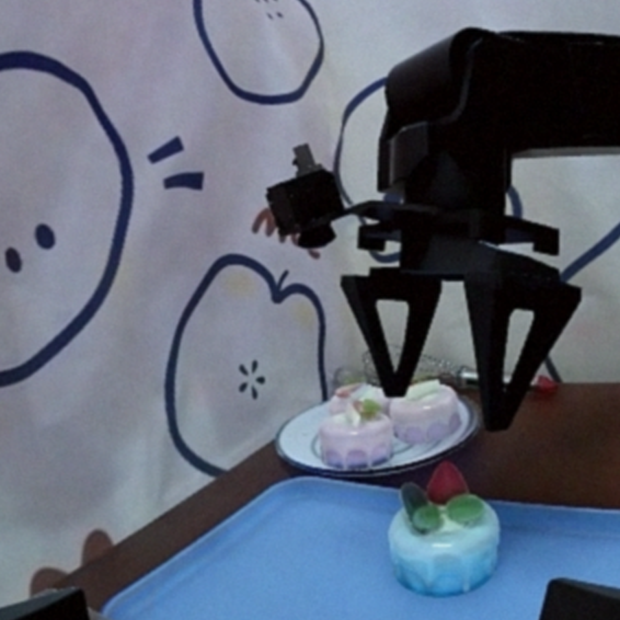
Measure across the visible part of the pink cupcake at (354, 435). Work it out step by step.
Real size ≈ 6.5 cm
Edge pixels: (318, 435), (393, 435)
Size in pixels = 393 - 318 = 75 px
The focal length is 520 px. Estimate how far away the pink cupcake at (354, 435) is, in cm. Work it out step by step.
Depth = focal length × real size / size in pixels = 520 × 6.5 / 75 = 45.1 cm
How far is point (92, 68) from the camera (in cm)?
37.6
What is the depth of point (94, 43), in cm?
36.1
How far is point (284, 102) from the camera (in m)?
0.59
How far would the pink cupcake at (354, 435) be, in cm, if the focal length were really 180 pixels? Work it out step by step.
Depth = focal length × real size / size in pixels = 180 × 6.5 / 75 = 15.6 cm
